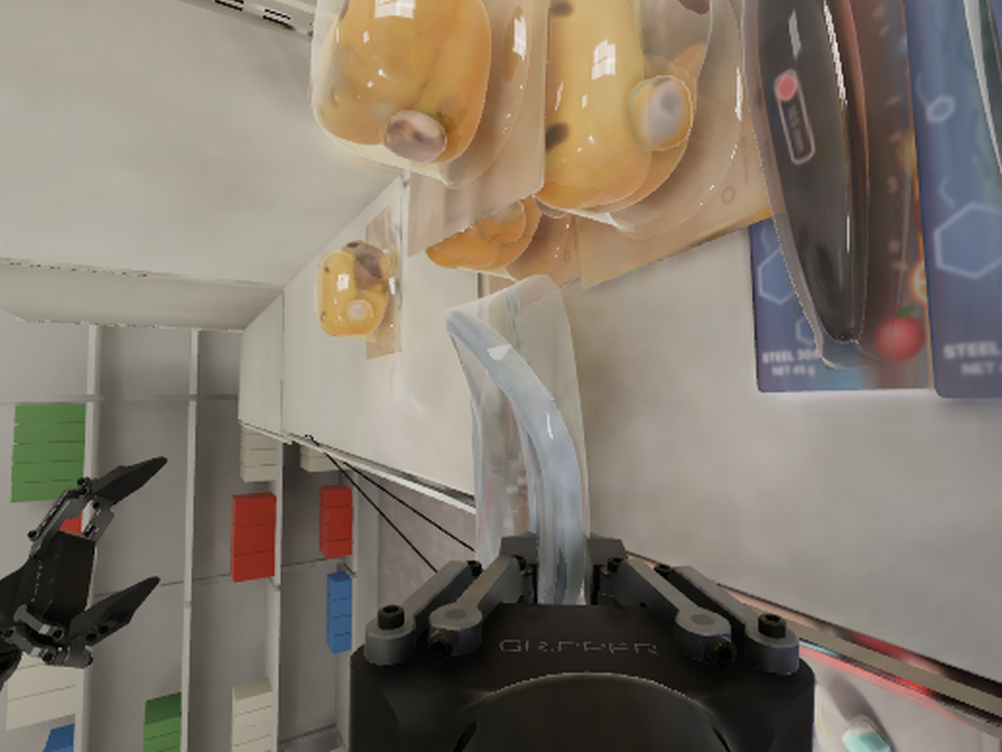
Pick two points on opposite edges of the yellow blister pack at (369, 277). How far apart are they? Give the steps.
Physical size ≈ 8.7 cm
Endpoints: (315, 277), (401, 277)
Size in the image = 401 - 315 = 86 px
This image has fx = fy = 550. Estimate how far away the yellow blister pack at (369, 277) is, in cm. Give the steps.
Depth = focal length × physical size / size in the image = 550 × 8.7 / 86 = 55.6 cm
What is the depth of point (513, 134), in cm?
21.7
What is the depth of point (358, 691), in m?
0.10
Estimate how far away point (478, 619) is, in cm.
11.4
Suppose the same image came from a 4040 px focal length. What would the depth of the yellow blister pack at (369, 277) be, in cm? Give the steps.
Depth = focal length × physical size / size in the image = 4040 × 8.7 / 86 = 408.7 cm
